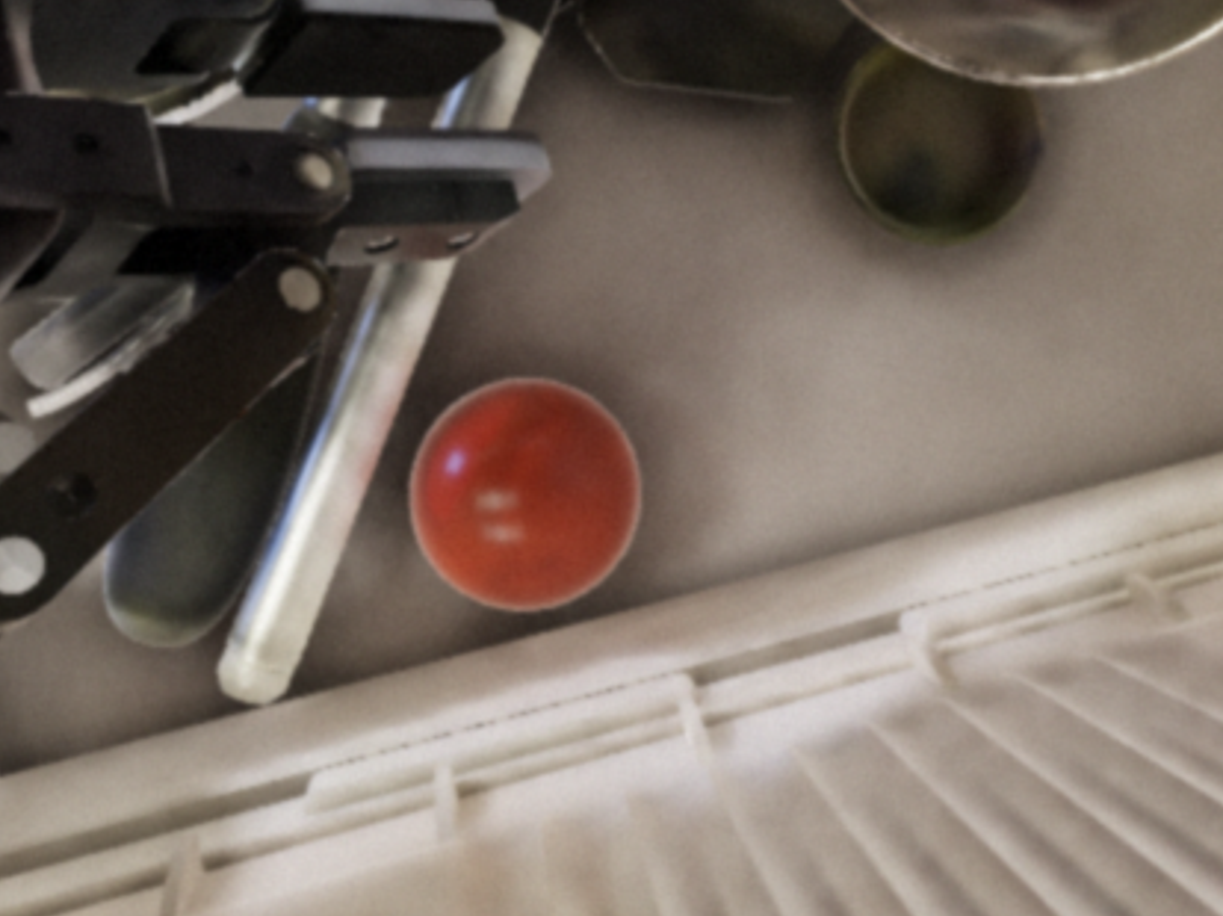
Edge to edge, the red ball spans 38 millimetres.
